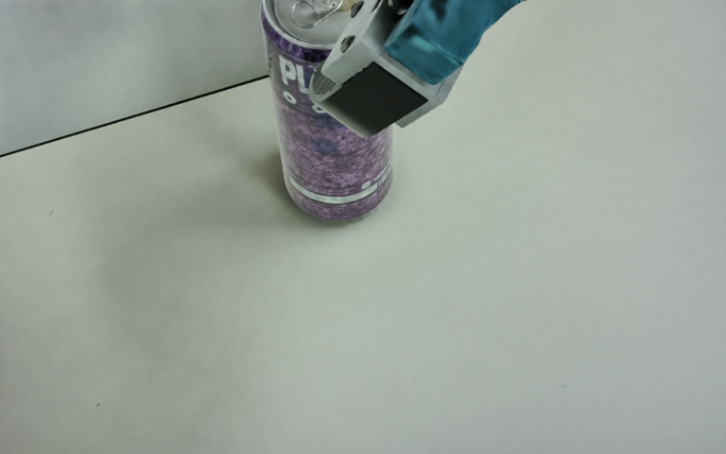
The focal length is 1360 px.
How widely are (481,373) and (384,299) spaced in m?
0.061

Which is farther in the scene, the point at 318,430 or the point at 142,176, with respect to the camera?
the point at 142,176

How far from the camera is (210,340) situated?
671 mm

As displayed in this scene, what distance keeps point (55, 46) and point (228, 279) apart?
14.2 cm

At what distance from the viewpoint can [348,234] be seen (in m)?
0.696

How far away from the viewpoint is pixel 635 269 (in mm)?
683

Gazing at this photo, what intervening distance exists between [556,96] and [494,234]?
0.294ft

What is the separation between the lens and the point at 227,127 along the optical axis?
2.384 ft

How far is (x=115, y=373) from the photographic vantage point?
664mm

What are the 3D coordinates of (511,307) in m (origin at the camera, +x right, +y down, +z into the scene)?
(0.074, 0.040, 0.675)

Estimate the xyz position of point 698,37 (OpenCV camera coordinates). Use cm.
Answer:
(18.3, -10.4, 74.6)

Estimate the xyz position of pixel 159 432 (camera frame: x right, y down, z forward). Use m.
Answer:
(-0.097, 0.098, 0.650)

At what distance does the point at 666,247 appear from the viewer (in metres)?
0.688

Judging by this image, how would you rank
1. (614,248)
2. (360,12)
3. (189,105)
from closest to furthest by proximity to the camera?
(360,12)
(614,248)
(189,105)

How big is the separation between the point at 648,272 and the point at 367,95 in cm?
27.7

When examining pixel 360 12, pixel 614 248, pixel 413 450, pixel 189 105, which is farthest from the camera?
pixel 189 105

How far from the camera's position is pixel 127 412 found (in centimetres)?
65.5

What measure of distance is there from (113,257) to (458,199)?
0.586ft

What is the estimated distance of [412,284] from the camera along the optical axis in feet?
2.238

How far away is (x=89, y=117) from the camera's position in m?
0.721

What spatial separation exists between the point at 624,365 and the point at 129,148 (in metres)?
0.280

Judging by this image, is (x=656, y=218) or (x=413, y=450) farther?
(x=656, y=218)

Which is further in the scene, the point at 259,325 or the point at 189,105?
the point at 189,105
